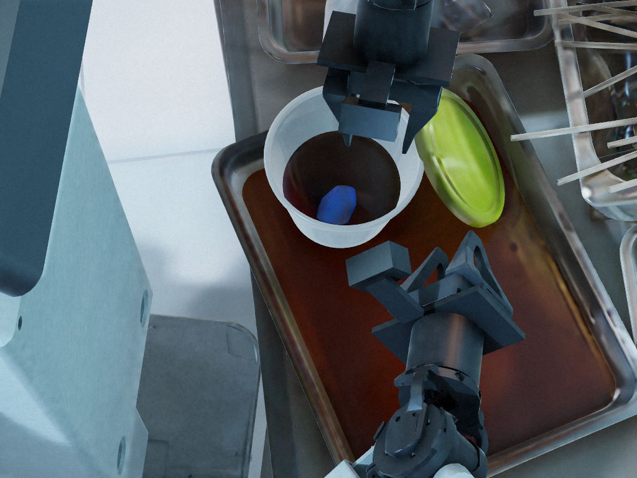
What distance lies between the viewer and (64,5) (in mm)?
728

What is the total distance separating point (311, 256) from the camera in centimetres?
130.7

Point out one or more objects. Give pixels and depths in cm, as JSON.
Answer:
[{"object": "small blue block", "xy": [334, 203], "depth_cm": 126.5}]

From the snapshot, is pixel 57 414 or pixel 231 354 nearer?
pixel 57 414

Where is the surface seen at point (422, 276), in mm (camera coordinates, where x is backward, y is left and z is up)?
(-1189, -84, -31)

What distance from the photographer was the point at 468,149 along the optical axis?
1302 millimetres

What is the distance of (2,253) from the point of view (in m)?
0.673

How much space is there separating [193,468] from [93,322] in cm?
78.8

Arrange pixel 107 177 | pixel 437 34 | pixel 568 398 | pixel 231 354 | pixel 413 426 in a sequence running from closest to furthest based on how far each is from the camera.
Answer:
pixel 107 177 → pixel 413 426 → pixel 437 34 → pixel 568 398 → pixel 231 354

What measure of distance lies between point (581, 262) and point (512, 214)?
0.086 metres

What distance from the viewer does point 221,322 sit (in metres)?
1.796

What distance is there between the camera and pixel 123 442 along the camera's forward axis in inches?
44.88

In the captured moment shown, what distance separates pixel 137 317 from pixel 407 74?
282 mm

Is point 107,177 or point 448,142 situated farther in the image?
point 448,142

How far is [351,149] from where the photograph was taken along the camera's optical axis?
130.8 cm

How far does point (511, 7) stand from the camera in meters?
1.397

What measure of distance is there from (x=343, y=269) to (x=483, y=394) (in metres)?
0.166

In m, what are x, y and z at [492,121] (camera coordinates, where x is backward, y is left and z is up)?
(-1.340, -0.159, 0.108)
